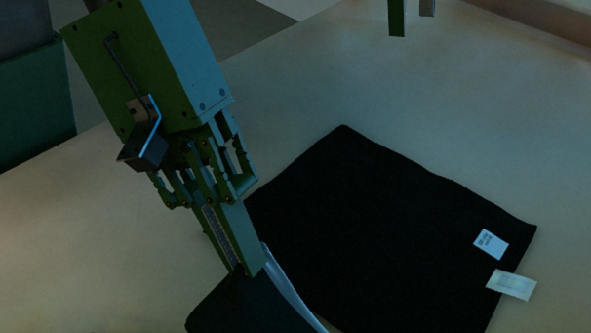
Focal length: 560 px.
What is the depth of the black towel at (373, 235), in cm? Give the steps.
Actual span ≈ 31.3 cm
Opposite edges: (279, 174), (493, 314)
Span in the image = √((493 - 279)² + (314 - 174)²) = 256 px
Depth = focal length × actual span / span in the image = 560 × 31.3 / 256 = 68.5 cm
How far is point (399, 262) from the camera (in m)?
0.661
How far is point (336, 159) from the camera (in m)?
0.794
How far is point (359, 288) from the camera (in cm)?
62.8
